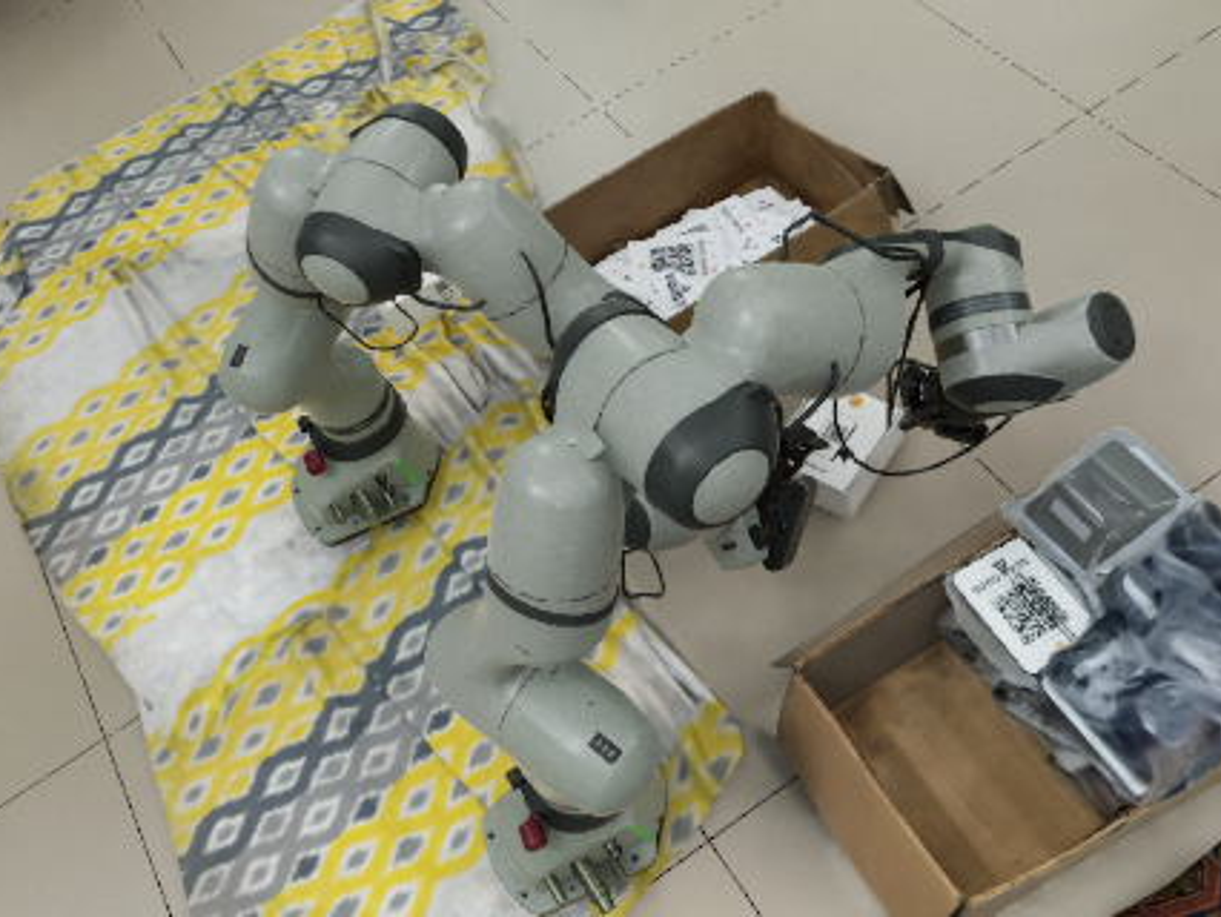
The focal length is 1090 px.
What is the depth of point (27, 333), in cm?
192.8
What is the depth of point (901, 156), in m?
1.79
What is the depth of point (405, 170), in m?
1.02
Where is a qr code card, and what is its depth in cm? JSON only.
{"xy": [643, 256], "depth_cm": 170.4}
